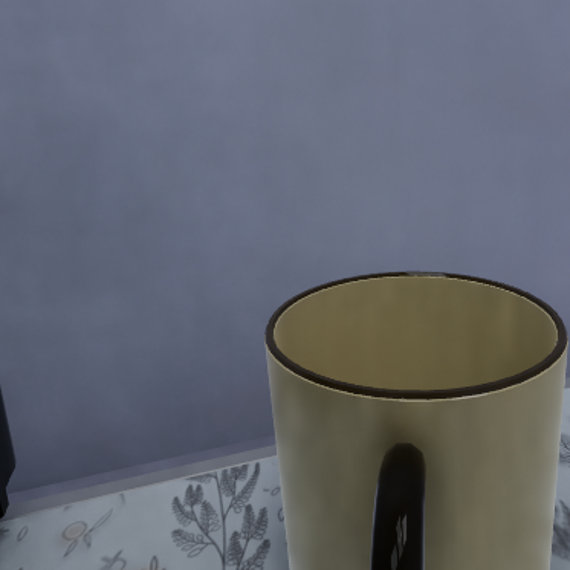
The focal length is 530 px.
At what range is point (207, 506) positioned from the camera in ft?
0.740

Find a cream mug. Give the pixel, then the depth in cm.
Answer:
(378, 459), 12.0 cm

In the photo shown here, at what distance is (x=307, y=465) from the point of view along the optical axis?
0.135 metres

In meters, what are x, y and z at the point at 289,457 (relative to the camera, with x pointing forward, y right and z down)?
(0.143, 0.003, 0.042)

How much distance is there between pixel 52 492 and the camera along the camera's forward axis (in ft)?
0.990

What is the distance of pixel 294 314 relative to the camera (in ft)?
0.559

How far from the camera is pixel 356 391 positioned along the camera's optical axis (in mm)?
117

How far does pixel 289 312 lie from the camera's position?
6.61 inches

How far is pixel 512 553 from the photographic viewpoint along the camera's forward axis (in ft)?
0.424

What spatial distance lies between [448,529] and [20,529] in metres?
0.173

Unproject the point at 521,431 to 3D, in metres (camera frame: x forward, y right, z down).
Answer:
(0.118, 0.054, 0.032)

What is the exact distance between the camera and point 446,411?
112 mm
